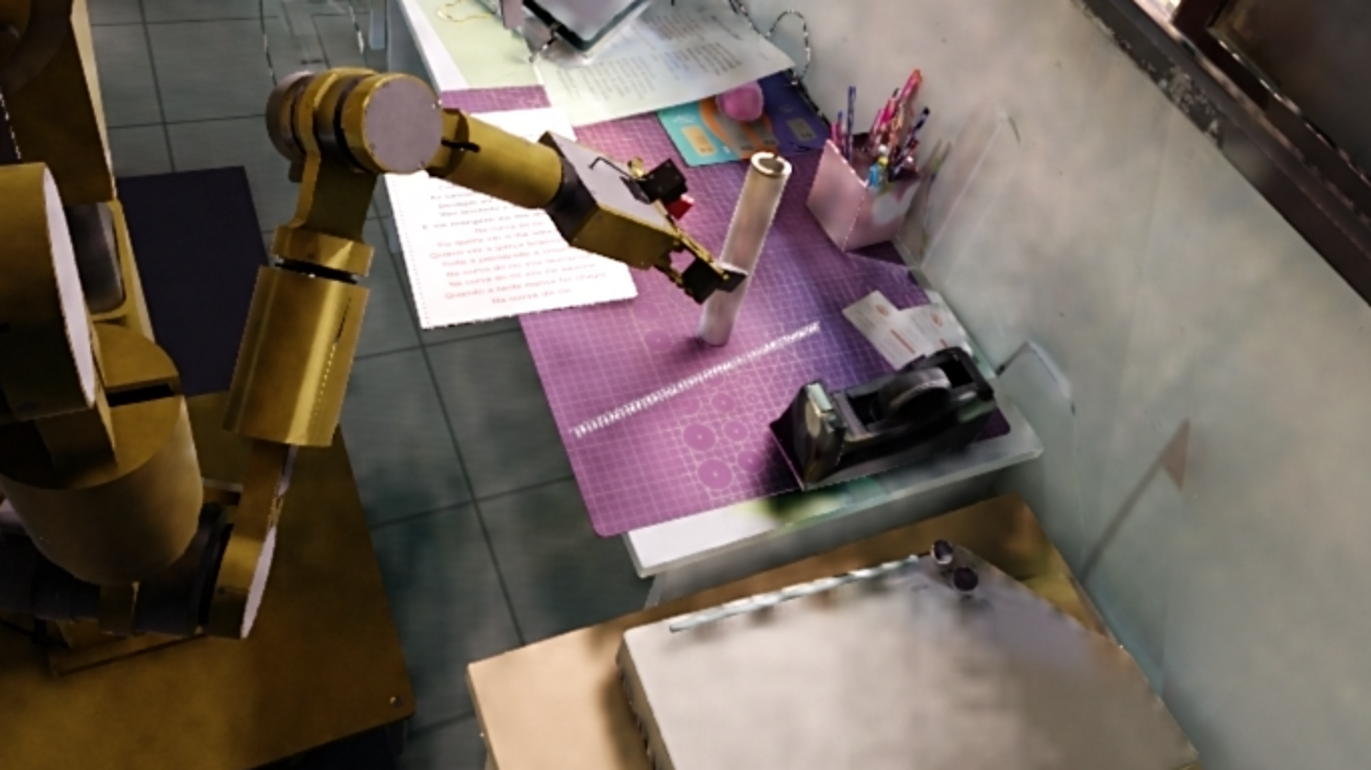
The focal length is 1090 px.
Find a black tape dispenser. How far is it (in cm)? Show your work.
Position in the image: (904, 434)
Edge pixels: (777, 443), (994, 389)
Apparent span = sqrt((994 - 777)^2 + (443 - 389)^2) = 224 px
Physical span ≈ 21.0 cm
Depth = focal length * physical span / apparent span = 1090 * 21.0 / 224 = 102.2 cm
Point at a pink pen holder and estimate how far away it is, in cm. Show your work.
Position in the image: (844, 205)
Edge pixels: (815, 178), (907, 208)
Apparent span = sqrt((907 - 815)^2 + (208 - 178)^2) = 97 px
Physical span ≈ 10.9 cm
Depth = focal length * physical span / apparent span = 1090 * 10.9 / 97 = 122.5 cm
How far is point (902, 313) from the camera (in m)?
1.192
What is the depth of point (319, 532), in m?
1.331
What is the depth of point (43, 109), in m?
0.621
